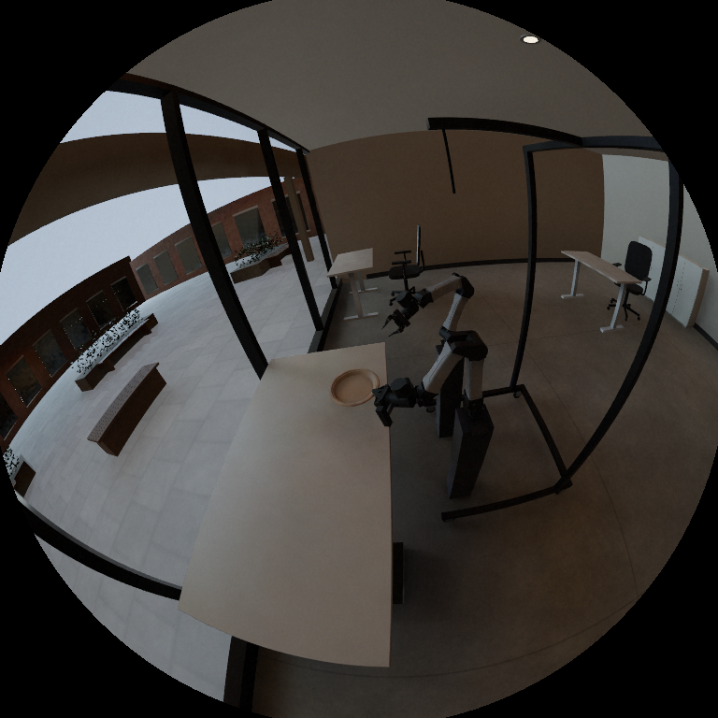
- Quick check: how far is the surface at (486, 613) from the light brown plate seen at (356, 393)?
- The distance is about 56.2 inches.
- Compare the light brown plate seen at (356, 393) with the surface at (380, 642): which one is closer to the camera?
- The surface at (380, 642) is nearer.
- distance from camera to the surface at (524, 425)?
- The depth is 64.8 inches.
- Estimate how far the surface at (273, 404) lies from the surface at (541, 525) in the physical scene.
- Somewhere around 70.3 inches.
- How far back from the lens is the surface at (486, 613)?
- Close to 28.7 inches.
